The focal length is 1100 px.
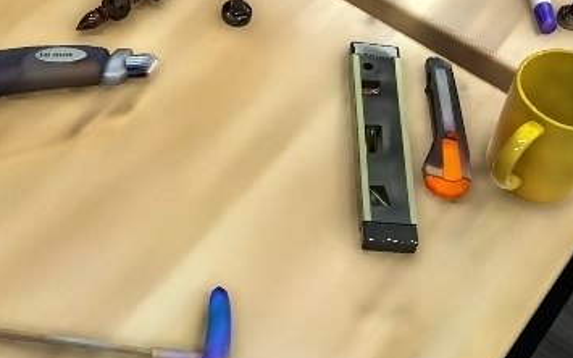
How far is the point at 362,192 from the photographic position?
0.881 meters

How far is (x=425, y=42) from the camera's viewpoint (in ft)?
3.466

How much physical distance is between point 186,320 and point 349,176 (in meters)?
0.192

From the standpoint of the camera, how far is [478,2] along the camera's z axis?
1062 millimetres

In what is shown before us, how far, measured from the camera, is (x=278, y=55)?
38.73 inches

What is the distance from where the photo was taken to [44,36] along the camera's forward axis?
960 mm

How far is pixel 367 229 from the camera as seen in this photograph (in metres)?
0.864

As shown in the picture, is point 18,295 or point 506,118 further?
point 506,118

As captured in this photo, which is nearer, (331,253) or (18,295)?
(18,295)

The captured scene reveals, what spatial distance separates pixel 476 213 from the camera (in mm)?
908

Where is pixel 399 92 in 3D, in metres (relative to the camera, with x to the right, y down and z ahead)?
(0.097, -0.074, 0.951)

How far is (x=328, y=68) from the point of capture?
3.224ft

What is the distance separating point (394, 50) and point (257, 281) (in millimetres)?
268

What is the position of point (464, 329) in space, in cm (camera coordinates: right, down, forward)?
(13.2, 11.2, 84.1)

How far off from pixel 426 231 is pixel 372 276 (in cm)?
6.6

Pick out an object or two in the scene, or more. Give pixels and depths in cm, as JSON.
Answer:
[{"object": "yellow mug", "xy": [535, 163], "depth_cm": 88.0}]
